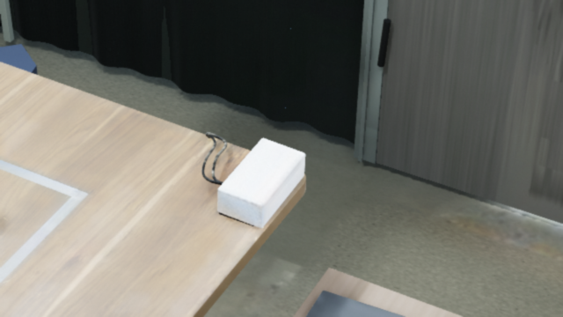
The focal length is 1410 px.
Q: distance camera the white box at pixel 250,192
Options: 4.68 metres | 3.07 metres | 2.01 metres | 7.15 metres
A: 2.01 metres
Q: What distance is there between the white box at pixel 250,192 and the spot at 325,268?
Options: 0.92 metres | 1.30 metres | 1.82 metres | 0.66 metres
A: 1.30 metres
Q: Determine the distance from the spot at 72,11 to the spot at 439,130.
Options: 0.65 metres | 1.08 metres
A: 1.08 metres
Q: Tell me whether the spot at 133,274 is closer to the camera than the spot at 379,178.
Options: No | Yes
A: Yes
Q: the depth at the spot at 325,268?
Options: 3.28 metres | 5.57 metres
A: 3.28 metres
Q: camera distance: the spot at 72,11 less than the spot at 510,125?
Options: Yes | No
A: No
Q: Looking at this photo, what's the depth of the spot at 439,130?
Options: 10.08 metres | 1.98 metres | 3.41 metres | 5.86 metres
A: 3.41 metres
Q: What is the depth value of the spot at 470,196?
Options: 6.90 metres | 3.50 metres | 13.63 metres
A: 3.50 metres
